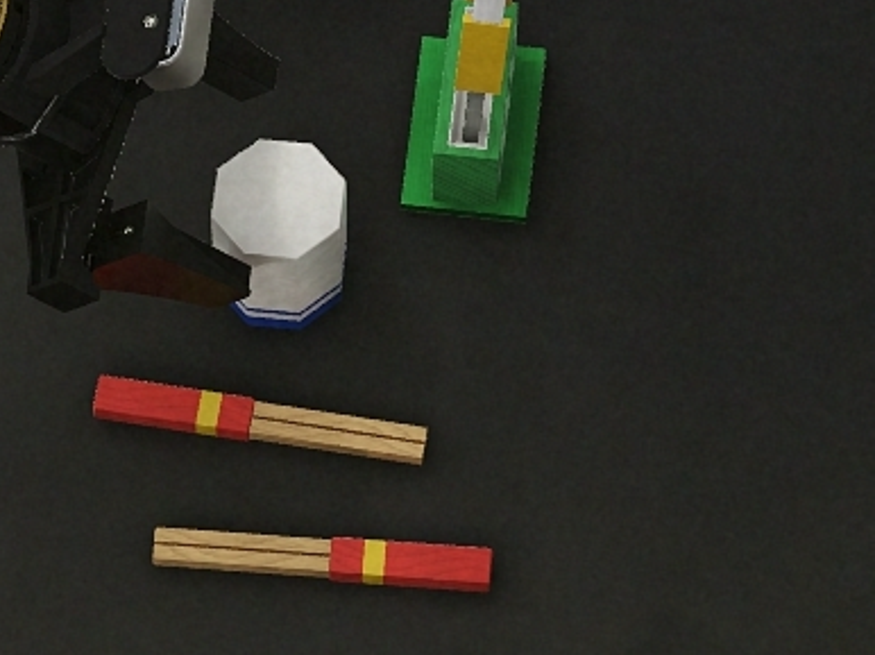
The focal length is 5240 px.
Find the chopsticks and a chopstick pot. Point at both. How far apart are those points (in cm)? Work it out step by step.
Chopsticks: pixel (420, 567), depth: about 200.7 cm
Chopstick pot: pixel (295, 239), depth: about 200.7 cm
Difference across the image: about 13.5 cm
Depth difference = 200.7 - 200.7 = 0.0 cm
Straight-line distance = sqrt(difference across the image^2 + depth difference^2) = sqrt(13.5^2 + 0.0^2) = 13.5 cm
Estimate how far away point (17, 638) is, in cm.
201.2
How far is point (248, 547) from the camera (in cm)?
201.5
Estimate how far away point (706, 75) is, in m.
2.105
